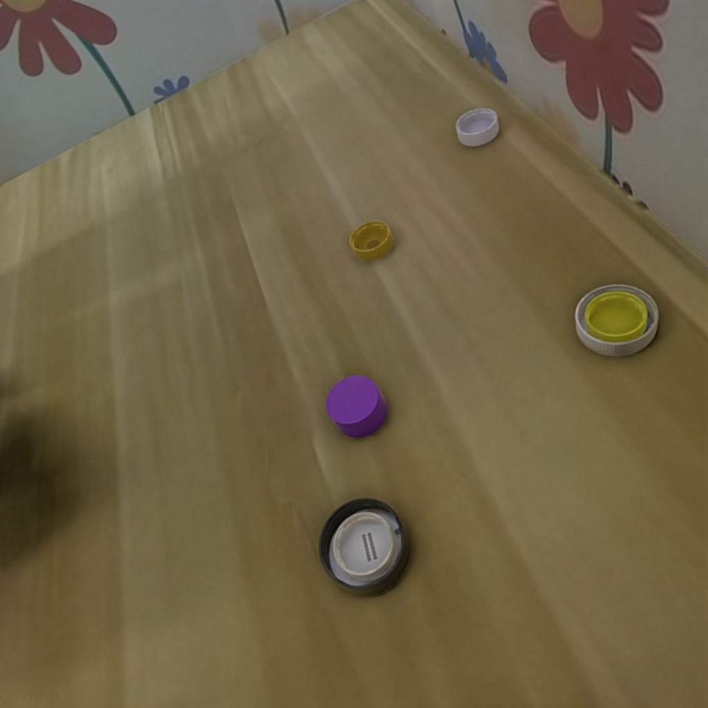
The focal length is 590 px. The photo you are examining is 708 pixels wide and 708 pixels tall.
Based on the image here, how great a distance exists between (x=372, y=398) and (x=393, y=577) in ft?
0.307

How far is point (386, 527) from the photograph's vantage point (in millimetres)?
285

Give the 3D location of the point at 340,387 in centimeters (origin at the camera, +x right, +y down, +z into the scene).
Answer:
(-0.8, 1.9, 33.2)

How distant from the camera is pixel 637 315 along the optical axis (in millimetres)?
313

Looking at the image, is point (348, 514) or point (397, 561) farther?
point (348, 514)

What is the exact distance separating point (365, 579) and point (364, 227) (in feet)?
0.793

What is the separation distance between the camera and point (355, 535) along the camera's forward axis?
0.295 meters

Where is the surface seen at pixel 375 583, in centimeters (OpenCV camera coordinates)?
(1.0, 10.4, 26.7)

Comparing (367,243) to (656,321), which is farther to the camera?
(367,243)

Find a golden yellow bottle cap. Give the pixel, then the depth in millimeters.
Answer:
[364, 243], 419 millimeters

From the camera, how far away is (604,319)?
31.8 cm

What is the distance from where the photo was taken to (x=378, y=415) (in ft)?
1.059

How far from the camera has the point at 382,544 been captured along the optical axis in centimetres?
28.8

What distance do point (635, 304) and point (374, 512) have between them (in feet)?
0.577

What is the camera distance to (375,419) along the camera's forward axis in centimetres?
32.1

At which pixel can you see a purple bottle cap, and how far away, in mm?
(366, 415), 316 mm

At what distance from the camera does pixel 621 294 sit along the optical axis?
31.4 centimetres

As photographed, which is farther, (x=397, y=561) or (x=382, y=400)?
(x=382, y=400)
